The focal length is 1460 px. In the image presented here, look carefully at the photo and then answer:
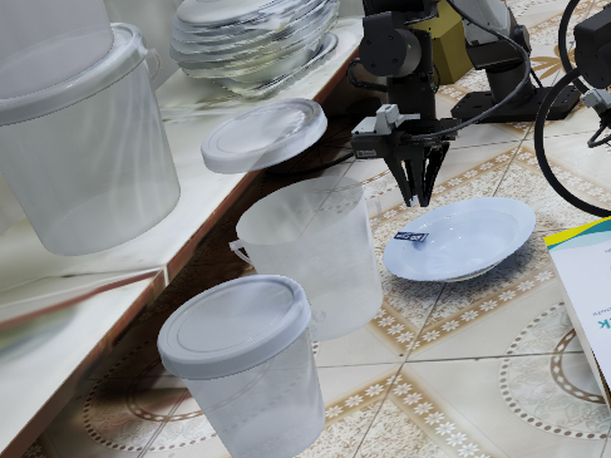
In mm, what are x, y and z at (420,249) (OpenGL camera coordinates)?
(150, -26, -1897)

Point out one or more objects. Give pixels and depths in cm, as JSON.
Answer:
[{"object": "plate", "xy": [484, 231], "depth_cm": 189.4}]

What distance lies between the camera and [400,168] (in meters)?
1.730

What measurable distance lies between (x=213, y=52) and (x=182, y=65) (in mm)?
69

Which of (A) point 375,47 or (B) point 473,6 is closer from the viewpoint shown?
(A) point 375,47

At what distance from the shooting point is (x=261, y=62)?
2137 millimetres

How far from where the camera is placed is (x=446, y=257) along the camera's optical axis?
6.161ft

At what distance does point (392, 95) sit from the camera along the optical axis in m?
1.722

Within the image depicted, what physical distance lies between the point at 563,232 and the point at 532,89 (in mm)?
601

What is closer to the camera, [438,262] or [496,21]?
[438,262]

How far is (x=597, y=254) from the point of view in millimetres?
1565

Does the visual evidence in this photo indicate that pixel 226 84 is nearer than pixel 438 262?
No

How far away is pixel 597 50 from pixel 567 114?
2.040ft

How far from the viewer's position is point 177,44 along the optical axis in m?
2.207

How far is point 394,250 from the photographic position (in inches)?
73.92

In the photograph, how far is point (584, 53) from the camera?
1563 millimetres

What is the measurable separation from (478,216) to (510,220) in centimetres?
5.4

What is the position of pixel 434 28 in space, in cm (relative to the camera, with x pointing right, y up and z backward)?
(21.3, 33.2, -241.6)
